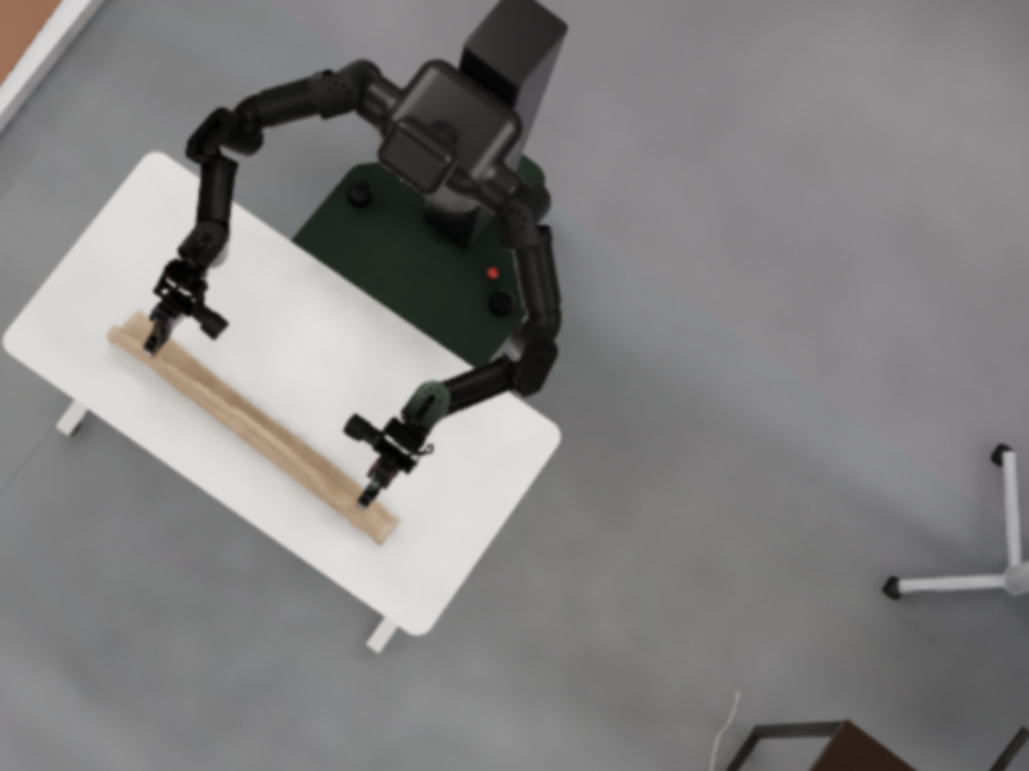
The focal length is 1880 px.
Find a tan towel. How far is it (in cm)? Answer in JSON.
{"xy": [275, 445], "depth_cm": 425.8}
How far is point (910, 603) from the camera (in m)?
5.22
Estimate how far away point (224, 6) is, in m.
5.38
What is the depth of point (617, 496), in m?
5.21
